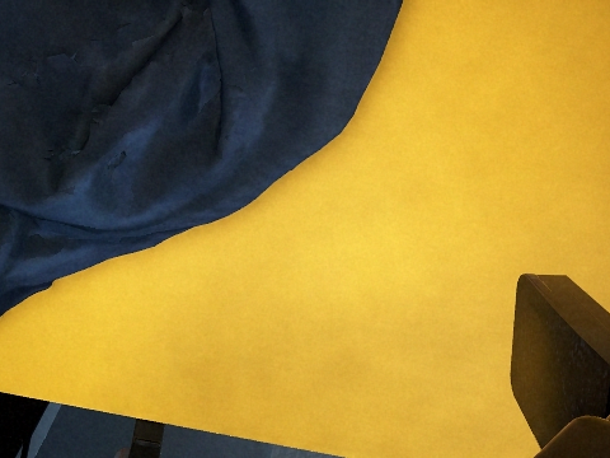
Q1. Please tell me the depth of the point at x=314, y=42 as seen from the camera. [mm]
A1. 317 mm.

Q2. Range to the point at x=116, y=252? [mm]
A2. 356 mm.

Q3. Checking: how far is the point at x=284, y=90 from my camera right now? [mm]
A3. 326 mm.

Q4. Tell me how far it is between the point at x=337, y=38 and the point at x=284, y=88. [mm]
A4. 29 mm.

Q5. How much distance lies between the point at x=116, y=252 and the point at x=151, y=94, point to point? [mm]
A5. 75 mm.

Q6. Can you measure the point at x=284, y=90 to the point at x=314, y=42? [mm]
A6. 23 mm.

